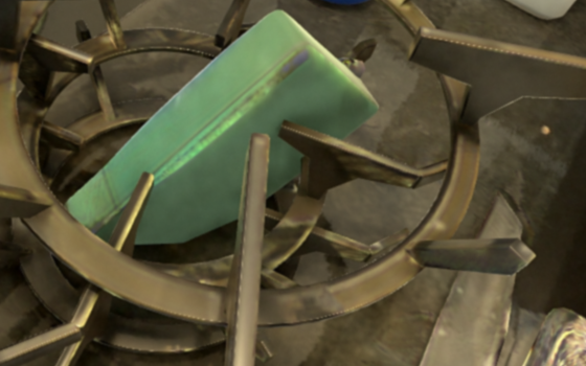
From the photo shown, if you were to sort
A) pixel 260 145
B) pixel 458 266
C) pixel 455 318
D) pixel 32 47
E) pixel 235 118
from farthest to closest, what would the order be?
pixel 455 318 → pixel 32 47 → pixel 235 118 → pixel 458 266 → pixel 260 145

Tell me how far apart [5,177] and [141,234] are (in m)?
0.07

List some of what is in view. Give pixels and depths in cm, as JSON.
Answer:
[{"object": "burner grate", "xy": [139, 336], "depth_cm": 26.1}]

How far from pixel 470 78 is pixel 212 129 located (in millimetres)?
95

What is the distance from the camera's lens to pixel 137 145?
223 millimetres

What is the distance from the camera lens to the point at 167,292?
0.18 m

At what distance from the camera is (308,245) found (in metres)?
0.27

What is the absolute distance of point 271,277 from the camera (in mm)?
219

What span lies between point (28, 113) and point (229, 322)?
149mm

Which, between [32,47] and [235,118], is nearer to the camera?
[235,118]

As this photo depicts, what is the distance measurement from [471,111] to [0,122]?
16.8 centimetres

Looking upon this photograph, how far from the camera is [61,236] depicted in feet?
0.61

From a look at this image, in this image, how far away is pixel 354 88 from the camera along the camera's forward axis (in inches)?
9.63

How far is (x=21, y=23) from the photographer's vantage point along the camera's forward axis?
22.4 centimetres

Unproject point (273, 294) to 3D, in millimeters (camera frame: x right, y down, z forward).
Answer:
(-6, 35, 190)

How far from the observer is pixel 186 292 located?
185 millimetres

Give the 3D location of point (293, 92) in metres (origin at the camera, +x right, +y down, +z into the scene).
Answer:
(0.000, -0.032, 0.217)

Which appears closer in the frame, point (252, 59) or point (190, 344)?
point (252, 59)
